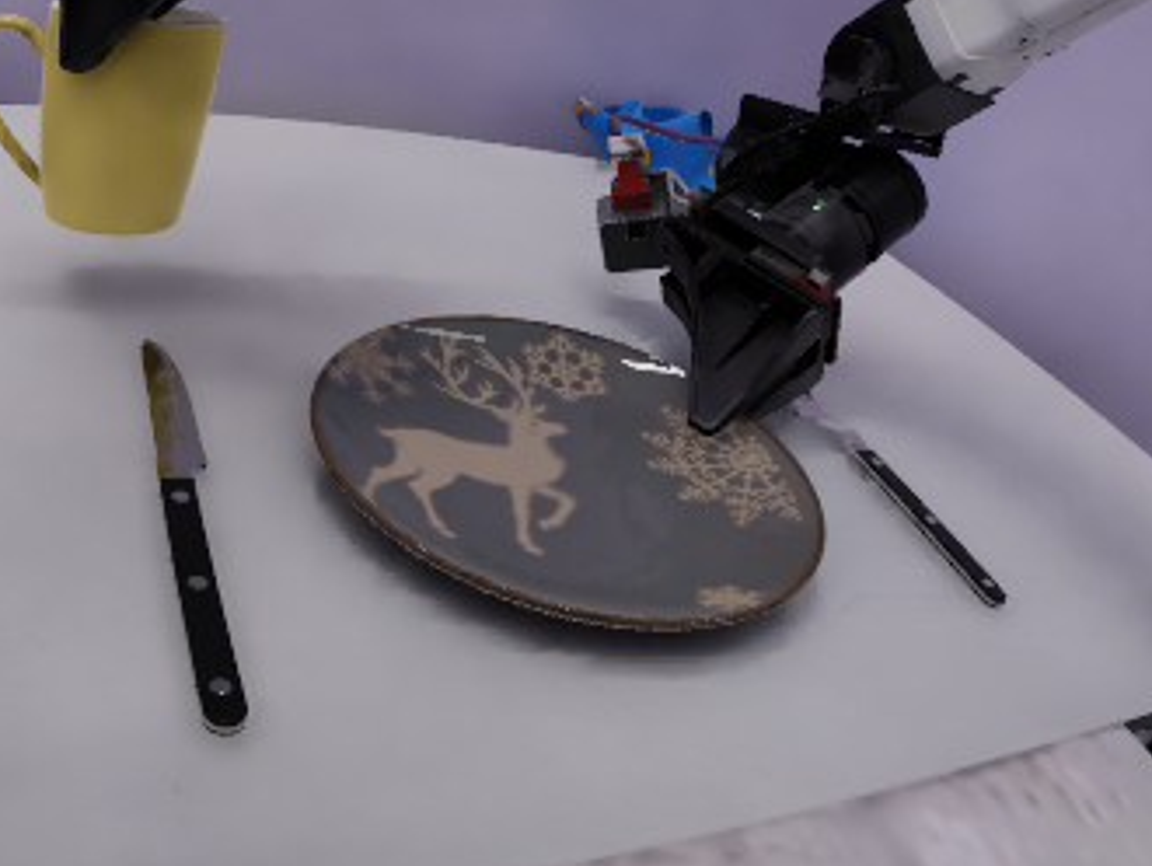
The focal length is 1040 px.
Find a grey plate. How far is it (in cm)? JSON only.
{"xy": [434, 455], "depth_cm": 40.8}
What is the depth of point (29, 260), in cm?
47.3
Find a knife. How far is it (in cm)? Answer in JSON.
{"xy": [207, 644], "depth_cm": 29.3}
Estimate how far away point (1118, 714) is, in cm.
40.5
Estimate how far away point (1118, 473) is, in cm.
64.8
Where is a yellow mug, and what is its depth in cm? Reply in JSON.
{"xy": [99, 144], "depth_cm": 38.9}
